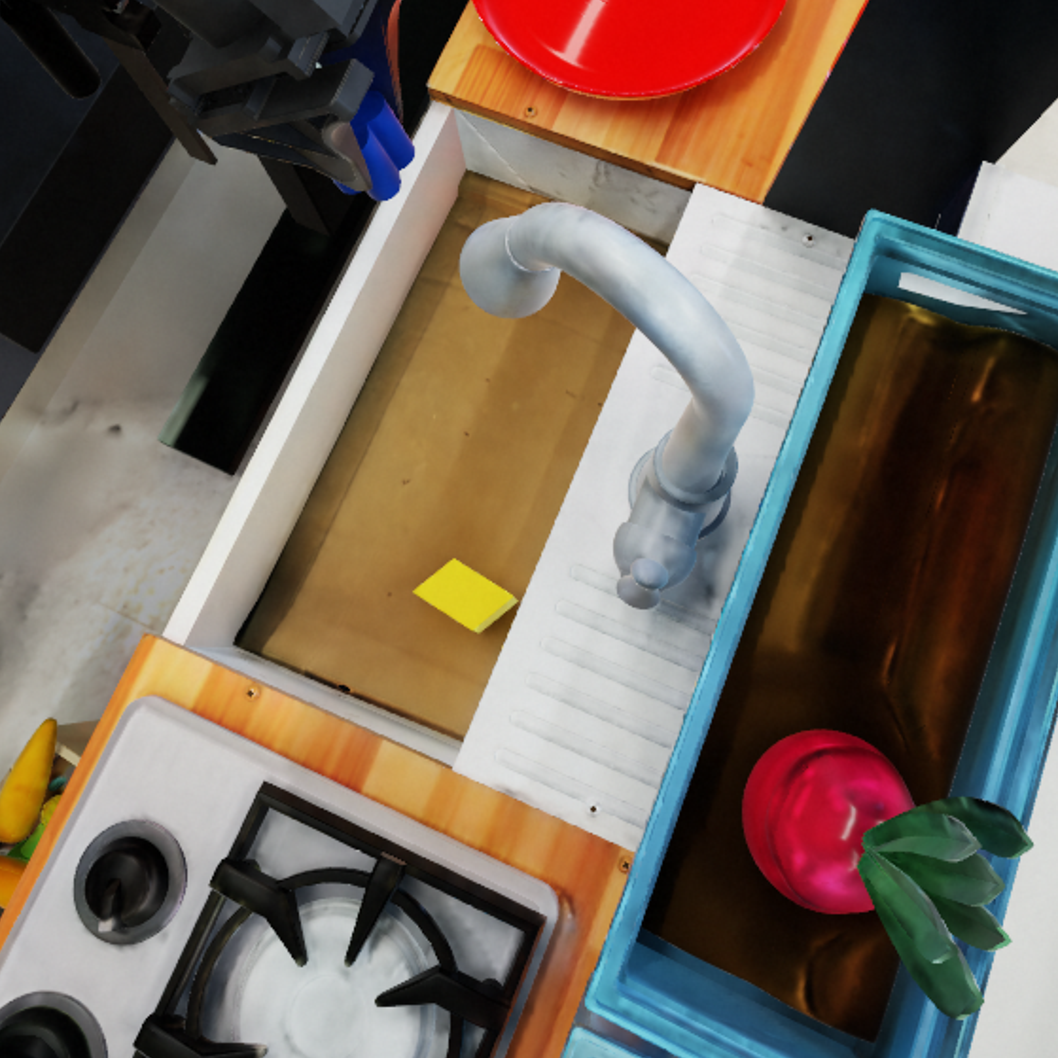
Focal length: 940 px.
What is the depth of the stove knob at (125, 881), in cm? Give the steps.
True span: about 3.7 cm
Edge pixels: (111, 840), (140, 925)
Span in pixels = sqrt((140 - 111)^2 + (925 - 840)^2) = 90 px
Distance from the camera = focal length * true span / span in pixels = 940 * 3.7 / 90 = 38.6 cm
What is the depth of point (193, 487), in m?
1.052
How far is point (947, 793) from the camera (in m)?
0.295
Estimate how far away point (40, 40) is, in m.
0.531
